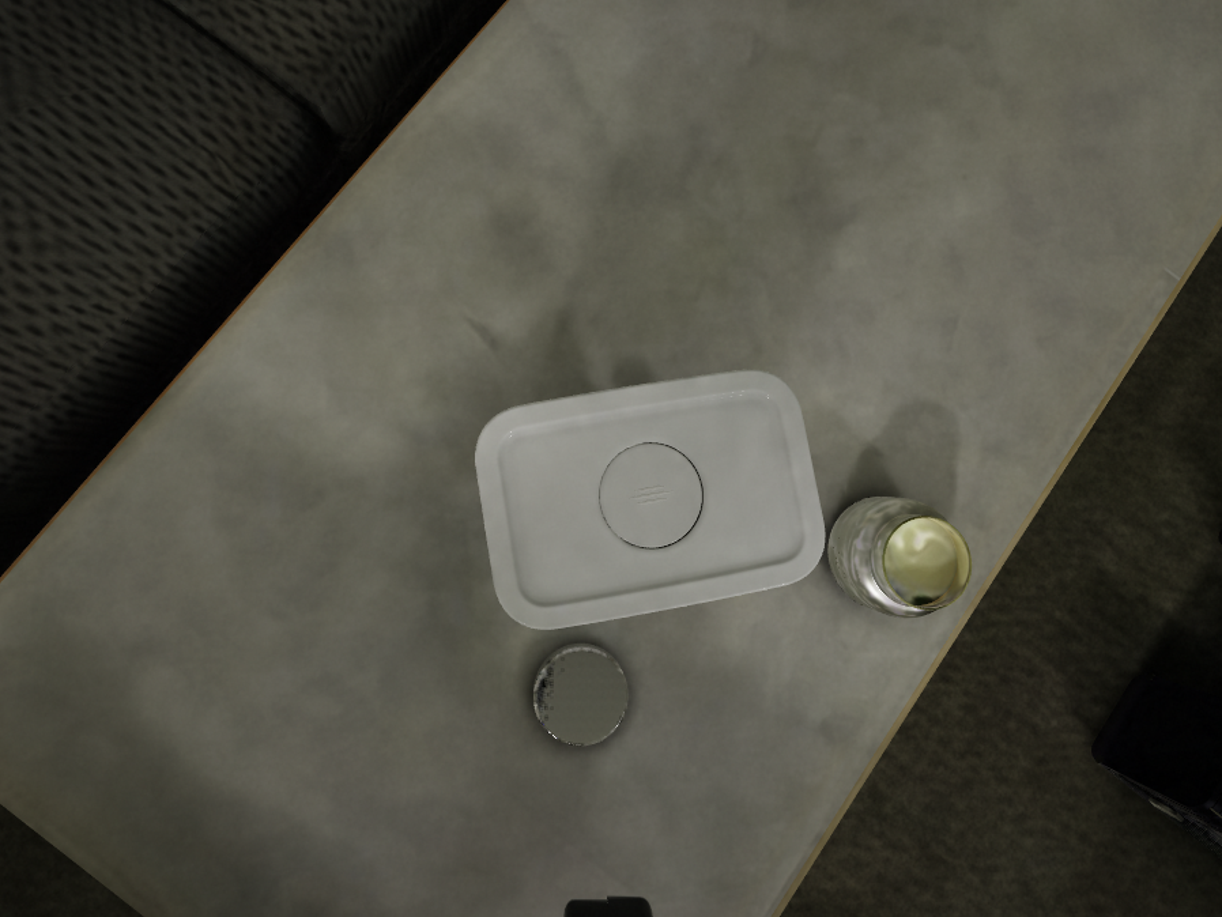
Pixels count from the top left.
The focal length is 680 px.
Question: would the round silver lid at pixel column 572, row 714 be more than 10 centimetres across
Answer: Nope

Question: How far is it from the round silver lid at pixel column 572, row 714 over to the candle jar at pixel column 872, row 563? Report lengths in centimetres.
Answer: Roughly 22.1 centimetres

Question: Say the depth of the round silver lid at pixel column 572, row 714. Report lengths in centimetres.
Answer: Roughly 45.3 centimetres

